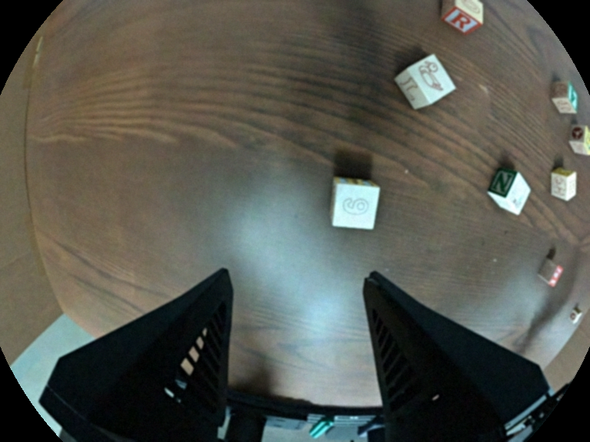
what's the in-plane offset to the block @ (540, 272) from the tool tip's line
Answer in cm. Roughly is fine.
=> 35 cm right and 8 cm down in the tool frame.
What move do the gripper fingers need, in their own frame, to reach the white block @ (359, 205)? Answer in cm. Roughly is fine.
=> It's 4 cm right, 1 cm up and 6 cm forward.
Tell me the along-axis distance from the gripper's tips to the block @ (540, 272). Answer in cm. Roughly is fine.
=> Looks like 6 cm.
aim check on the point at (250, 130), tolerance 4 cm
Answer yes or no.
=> No
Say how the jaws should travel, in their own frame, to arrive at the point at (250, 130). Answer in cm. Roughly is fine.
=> The fingertips will meet the point at (250, 130) after a gripper-frame move of 4 cm left, 5 cm up and 11 cm forward.
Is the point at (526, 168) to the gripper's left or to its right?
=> Right for the point at (526, 168).
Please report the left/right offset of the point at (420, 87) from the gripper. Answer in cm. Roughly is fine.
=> Maybe 8 cm right.
